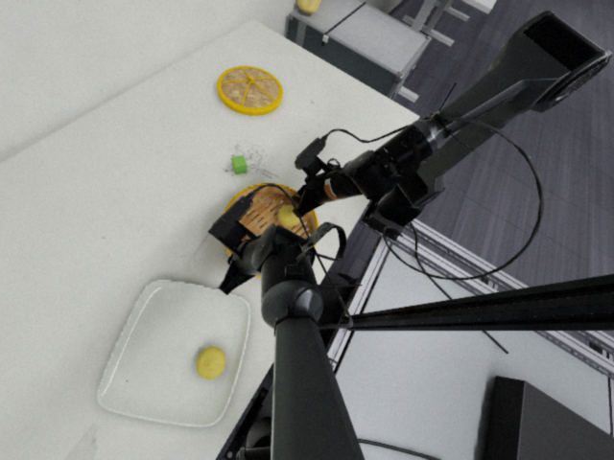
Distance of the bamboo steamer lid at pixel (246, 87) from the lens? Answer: about 73 cm
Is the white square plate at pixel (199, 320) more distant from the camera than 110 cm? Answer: no
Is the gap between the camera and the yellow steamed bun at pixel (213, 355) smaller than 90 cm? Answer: yes
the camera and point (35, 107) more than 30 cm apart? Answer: yes
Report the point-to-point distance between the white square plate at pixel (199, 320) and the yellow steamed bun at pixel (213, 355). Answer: about 8 cm
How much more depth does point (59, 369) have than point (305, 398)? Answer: about 26 cm
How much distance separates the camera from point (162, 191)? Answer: about 57 cm
